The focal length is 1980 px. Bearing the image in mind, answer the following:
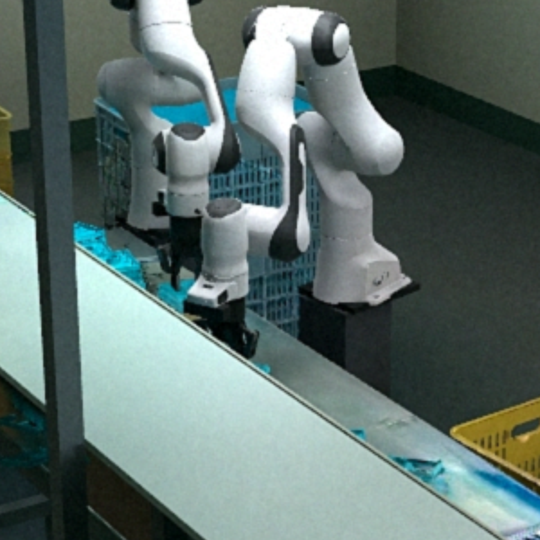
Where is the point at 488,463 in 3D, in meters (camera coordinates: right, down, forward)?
(0.388, 0.343, 3.491)

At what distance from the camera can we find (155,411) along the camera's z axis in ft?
9.67

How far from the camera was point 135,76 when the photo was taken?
175.85 inches

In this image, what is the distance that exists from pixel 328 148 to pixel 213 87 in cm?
27.8

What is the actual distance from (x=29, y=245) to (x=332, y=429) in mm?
925

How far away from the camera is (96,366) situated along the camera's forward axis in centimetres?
310.1

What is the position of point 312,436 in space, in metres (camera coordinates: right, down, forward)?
(0.061, 0.241, 2.865)

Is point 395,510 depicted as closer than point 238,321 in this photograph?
Yes

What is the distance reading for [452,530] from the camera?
2.60 metres

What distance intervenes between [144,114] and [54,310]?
1777 millimetres

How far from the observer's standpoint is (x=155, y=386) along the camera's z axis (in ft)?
9.95

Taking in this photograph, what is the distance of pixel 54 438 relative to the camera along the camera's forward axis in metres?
2.85

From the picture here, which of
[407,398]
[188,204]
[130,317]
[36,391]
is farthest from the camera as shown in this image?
[407,398]

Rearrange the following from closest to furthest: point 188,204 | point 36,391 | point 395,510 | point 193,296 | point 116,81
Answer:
1. point 395,510
2. point 36,391
3. point 193,296
4. point 188,204
5. point 116,81

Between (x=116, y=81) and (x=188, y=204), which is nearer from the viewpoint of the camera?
(x=188, y=204)

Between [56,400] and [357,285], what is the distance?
4.673 ft

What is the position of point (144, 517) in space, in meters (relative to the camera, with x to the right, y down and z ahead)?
(-0.201, 0.398, 3.178)

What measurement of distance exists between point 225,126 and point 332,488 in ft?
5.02

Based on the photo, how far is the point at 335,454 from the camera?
281.1 cm

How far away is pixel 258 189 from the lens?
18.570 feet

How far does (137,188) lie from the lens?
4577 mm

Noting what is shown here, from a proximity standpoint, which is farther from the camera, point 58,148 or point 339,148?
point 339,148

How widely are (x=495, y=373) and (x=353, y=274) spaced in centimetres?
161.9
